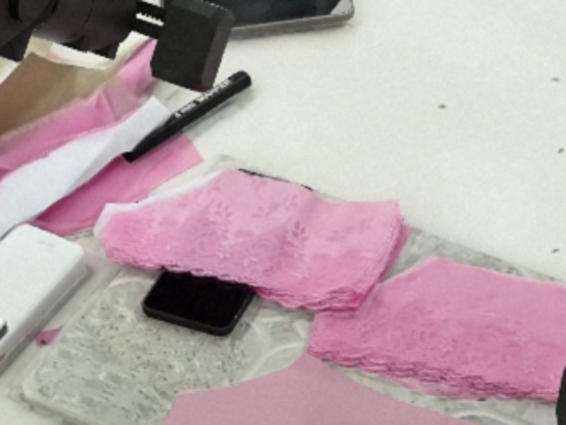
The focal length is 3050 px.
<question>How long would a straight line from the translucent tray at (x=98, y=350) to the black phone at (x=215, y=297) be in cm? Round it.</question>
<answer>Approximately 10 centimeters.</answer>
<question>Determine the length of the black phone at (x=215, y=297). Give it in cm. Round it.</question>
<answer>Approximately 8 centimeters.</answer>
